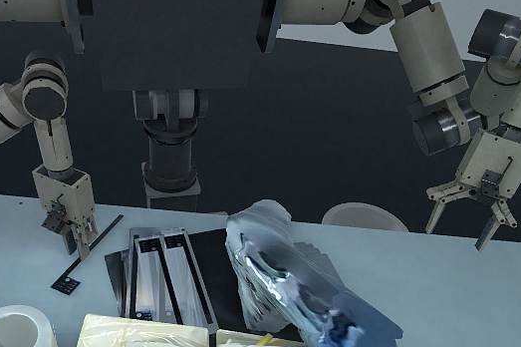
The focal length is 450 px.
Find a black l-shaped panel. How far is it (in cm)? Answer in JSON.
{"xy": [62, 285], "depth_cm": 82.7}
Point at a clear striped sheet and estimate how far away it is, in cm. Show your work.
Position in the image: (169, 256)
Opposite edges: (146, 292), (202, 280)
Size in the image = sqrt((202 - 146)^2 + (292 - 280)^2) = 57 px
Physical size ≈ 10.4 cm
Distance = focal length * physical size / size in the image = 450 * 10.4 / 57 = 82.1 cm
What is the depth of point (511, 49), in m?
0.632
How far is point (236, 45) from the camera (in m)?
0.844
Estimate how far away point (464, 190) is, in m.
0.710
